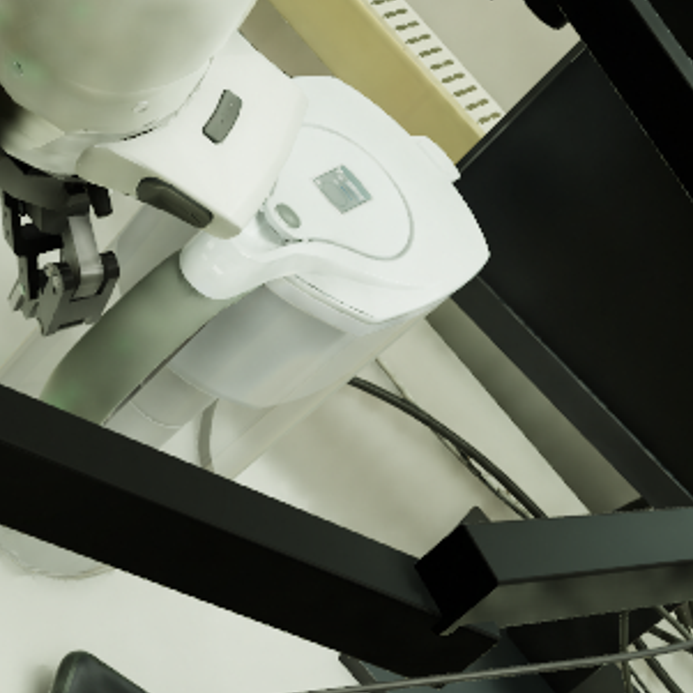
- front-most of the surface at (655, 436), the surface at (164, 61): The surface at (164, 61)
- the surface at (664, 454) depth estimate: 48.1 inches
- sensor-to-surface at (28, 581) distance: 44.2 inches
- depth of the surface at (514, 436): 63.0 inches
- lens-to-surface at (169, 622) distance: 46.5 inches
